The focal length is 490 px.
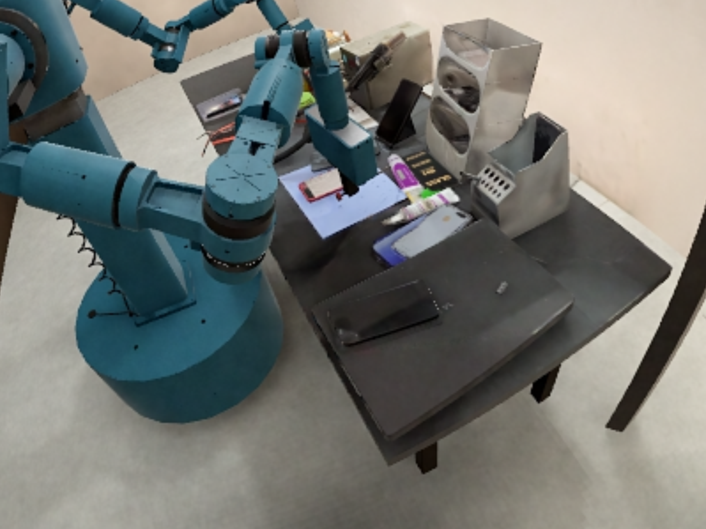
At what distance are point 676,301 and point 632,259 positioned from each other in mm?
114

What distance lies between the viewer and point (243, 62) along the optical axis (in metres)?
1.687

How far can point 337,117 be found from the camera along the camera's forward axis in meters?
0.736

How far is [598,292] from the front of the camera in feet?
2.412

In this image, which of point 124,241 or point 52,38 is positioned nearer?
point 52,38

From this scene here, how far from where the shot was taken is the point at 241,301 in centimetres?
117.6

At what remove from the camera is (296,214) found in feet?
3.290

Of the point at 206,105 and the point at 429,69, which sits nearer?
the point at 429,69

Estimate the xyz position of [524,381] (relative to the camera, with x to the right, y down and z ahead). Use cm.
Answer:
(24.8, 16.8, 66.2)

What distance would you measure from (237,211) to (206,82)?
1.375 metres

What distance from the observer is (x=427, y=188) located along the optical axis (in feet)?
3.210

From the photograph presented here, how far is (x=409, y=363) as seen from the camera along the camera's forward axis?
0.664 meters

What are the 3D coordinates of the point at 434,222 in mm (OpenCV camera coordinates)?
(150, -75, 888)

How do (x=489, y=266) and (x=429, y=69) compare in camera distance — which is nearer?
(x=489, y=266)

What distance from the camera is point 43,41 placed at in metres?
0.598

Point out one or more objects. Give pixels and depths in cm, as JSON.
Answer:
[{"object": "light blue rectangular sheet", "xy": [354, 213], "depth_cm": 96.5}, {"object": "black laptop", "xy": [455, 275], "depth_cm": 75.7}, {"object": "black phone", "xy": [365, 310], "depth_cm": 72.9}, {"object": "grey tool organizer", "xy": [529, 195], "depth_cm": 79.8}]

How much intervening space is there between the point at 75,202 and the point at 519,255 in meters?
0.641

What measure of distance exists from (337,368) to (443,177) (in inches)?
18.75
